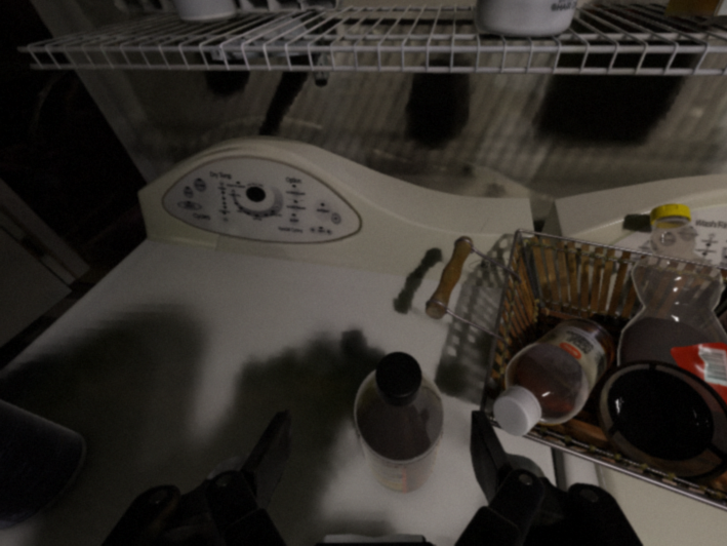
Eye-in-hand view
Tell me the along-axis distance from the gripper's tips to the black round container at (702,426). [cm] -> It's 9.8cm.
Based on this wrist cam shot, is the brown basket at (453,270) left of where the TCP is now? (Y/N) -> N
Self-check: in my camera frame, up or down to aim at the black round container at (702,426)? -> It has to go down to point at the black round container at (702,426).
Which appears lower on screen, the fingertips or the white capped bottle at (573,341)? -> The fingertips are lower in the picture.
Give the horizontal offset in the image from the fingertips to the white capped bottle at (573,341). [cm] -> Looks like 18.1cm to the right.
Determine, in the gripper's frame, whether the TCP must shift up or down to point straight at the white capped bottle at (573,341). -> In the gripper frame, the vertical direction toward the white capped bottle at (573,341) is down.
